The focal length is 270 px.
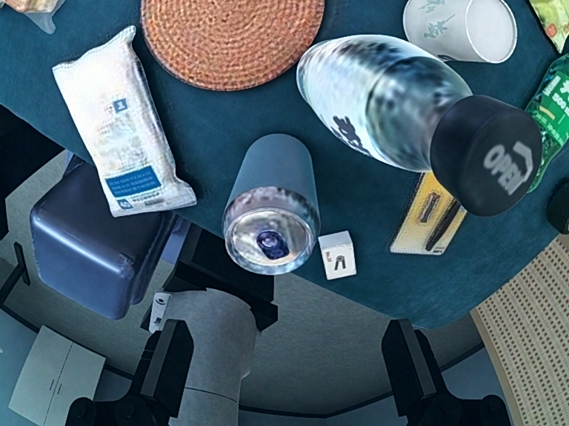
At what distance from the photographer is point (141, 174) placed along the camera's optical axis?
9.07 inches

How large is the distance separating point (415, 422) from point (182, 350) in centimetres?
9.3

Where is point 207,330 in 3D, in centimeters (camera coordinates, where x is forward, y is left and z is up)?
(30.6, 9.8, -14.9)

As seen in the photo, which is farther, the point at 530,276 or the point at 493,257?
the point at 530,276

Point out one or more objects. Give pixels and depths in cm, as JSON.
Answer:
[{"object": "bottle", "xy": [416, 89], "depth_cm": 6.9}, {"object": "small white box", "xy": [335, 259], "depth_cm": 31.3}, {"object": "drink can", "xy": [278, 228], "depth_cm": 16.1}]

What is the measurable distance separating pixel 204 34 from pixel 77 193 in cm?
32.7

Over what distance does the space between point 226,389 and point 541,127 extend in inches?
18.17

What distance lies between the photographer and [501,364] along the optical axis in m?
0.62

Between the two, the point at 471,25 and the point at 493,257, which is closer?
the point at 471,25

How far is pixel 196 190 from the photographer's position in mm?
280

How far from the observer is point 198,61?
0.644 feet

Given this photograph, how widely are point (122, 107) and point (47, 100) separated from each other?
0.447 feet

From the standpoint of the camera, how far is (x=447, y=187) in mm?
61

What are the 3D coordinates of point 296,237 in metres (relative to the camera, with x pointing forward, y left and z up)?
(0.166, -0.008, -0.015)

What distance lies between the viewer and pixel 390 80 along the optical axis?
76 millimetres

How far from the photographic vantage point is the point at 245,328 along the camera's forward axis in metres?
0.35

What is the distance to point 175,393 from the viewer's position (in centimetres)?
8.0

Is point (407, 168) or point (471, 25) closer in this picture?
point (407, 168)
